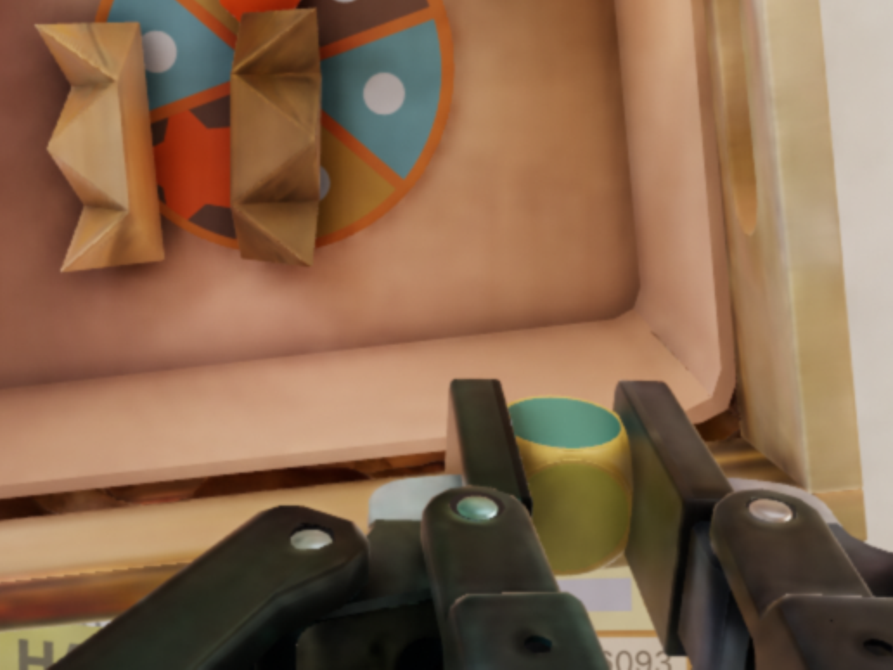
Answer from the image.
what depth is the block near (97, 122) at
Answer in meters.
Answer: 0.29 m
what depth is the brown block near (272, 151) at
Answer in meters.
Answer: 0.28 m
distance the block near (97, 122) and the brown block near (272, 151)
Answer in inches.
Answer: 2 in
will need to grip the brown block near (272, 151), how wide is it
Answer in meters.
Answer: 0.02 m
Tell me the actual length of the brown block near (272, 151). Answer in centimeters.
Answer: 6 cm
